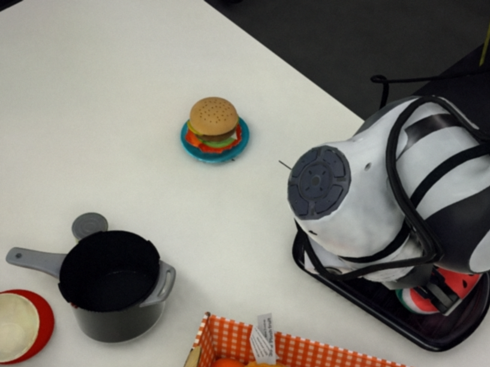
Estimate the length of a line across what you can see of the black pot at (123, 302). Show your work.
Actual span ~ 11.3 cm
Endpoints: (68, 302), (132, 232)
Span in pixels = sqrt((132 - 68)**2 + (302 - 232)**2) = 95 px
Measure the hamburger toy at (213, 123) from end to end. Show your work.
Actual span ~ 7.8 cm
Endpoints: (213, 96), (213, 152)
Span in pixels = 152 - 96 = 56 px
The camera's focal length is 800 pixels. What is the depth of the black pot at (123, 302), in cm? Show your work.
Depth = focal length * actual span / span in pixels = 800 * 11.3 / 95 = 95.2 cm
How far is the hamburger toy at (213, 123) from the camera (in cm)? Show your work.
Depth = focal length * actual span / span in pixels = 800 * 7.8 / 56 = 111.4 cm
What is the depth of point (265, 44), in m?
2.398
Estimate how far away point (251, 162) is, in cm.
113.2
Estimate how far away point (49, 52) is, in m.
1.231
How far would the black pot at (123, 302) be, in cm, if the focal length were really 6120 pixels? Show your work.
Depth = focal length * actual span / span in pixels = 6120 * 11.3 / 95 = 728.0 cm
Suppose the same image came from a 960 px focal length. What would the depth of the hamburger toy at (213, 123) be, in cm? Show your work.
Depth = focal length * actual span / span in pixels = 960 * 7.8 / 56 = 133.7 cm
